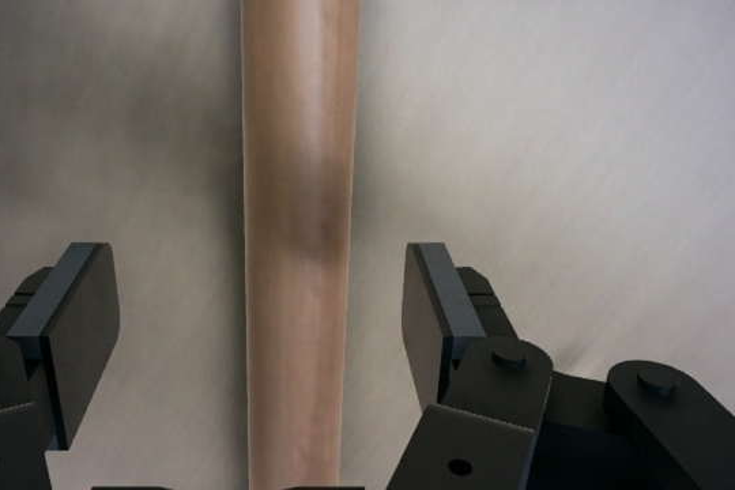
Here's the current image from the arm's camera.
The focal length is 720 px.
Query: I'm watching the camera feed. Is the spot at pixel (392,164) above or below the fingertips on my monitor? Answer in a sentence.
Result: The spot at pixel (392,164) appears above the fingertips in the photo.
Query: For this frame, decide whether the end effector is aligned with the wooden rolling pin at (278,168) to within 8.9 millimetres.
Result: no
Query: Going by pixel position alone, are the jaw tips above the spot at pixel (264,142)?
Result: No.
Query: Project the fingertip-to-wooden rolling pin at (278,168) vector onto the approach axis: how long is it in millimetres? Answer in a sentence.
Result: I'd say 17 millimetres.
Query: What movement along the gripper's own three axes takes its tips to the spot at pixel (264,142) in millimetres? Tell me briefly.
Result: Looks like 1 millimetre right, 25 millimetres up and 19 millimetres forward.
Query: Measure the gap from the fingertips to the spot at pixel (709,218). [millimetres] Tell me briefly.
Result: Close to 119 millimetres.
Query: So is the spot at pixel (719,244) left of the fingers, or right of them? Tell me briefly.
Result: Right, I think.
